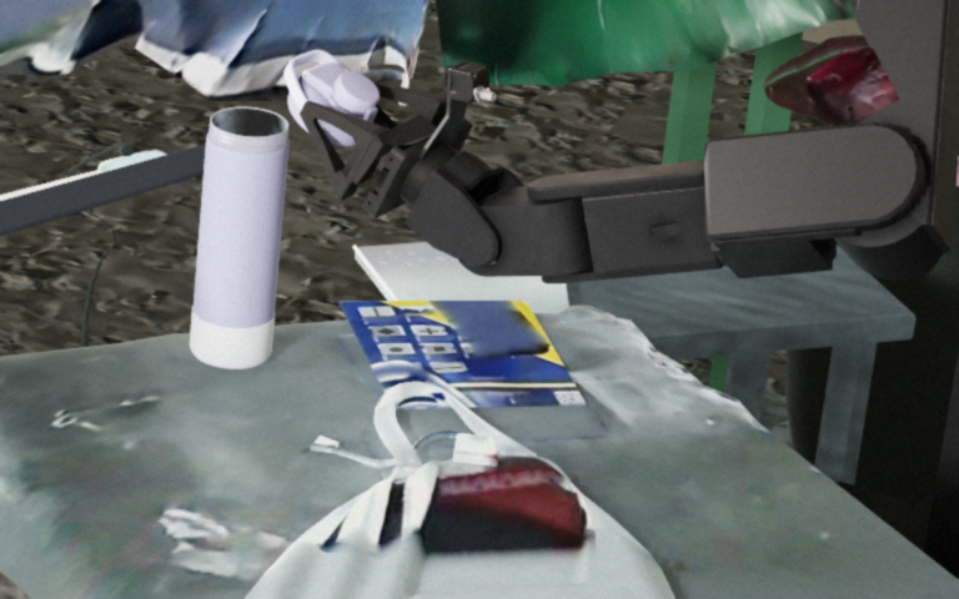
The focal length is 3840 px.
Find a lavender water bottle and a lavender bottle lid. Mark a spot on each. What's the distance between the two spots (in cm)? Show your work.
Lavender water bottle: at (227, 326), depth ≈ 315.3 cm
Lavender bottle lid: at (320, 86), depth ≈ 304.4 cm
Offset in the image plane ≈ 20.7 cm
Depth offset = 315.3 - 304.4 = 10.9 cm
Distance = √(offset in the image plane² + depth offset²) = √(20.7² + 10.9²) = 23.4 cm
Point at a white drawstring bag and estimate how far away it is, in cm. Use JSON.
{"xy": [468, 506], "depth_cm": 297.4}
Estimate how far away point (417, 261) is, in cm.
377.6
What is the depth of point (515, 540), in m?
2.930
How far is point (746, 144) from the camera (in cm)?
288.3
